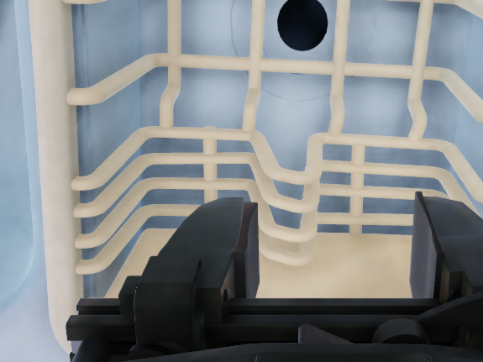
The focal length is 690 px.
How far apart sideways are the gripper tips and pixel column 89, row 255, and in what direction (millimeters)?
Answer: 67 mm to the left
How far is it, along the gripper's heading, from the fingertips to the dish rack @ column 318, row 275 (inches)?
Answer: 1.1 in
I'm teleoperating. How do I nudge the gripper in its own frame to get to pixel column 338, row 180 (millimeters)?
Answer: 7 mm to the right; 13 mm down; 73 mm forward
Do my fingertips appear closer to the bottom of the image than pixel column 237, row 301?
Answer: no
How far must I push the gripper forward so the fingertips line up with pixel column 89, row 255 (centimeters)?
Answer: 2.0 cm
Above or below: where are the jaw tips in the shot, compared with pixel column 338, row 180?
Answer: below
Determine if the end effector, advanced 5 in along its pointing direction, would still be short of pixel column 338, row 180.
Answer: no
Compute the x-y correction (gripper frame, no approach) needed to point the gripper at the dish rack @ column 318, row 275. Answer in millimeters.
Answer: 1 mm to the left; 27 mm down
